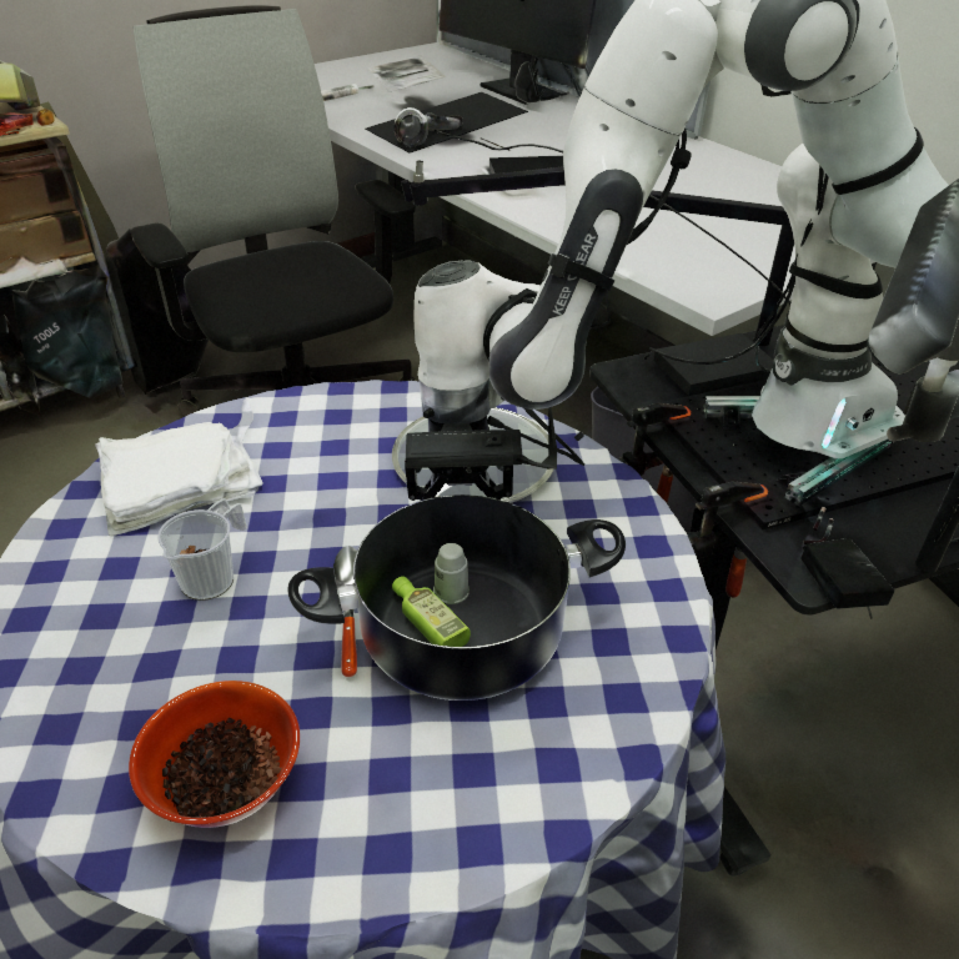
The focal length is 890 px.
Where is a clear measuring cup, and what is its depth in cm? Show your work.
Location: (200, 585)
Edge pixels: (195, 510), (224, 593)
Apparent span = √((224 - 195)² + (593 - 510)²) = 88 px
Actual span ≈ 10.8 cm
Distance from the camera = focal length × actual span / apparent span = 890 × 10.8 / 88 = 109.2 cm
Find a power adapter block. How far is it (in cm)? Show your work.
Location: (867, 590)
Edge pixels: (816, 542), (871, 606)
Apparent span = √((871 - 816)² + (606 - 542)²) = 84 px
Actual span ≈ 10.3 cm
Distance from the camera = focal length × actual span / apparent span = 890 × 10.3 / 84 = 109.1 cm
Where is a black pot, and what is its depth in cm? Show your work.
Location: (515, 545)
Edge pixels: (384, 518), (559, 640)
Apparent span = √((559 - 384)² + (640 - 518)²) = 213 px
Actual span ≈ 25.7 cm
Distance from the camera = focal length × actual span / apparent span = 890 × 25.7 / 213 = 107.4 cm
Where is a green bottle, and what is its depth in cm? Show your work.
Location: (442, 632)
Edge pixels: (415, 627), (441, 601)
Apparent span = √((441 - 415)² + (627 - 601)²) = 37 px
Actual span ≈ 4.3 cm
Distance from the camera = focal length × actual span / apparent span = 890 × 4.3 / 37 = 103.4 cm
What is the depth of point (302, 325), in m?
2.184
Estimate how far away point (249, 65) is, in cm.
221.5
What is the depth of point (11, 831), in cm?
86.6
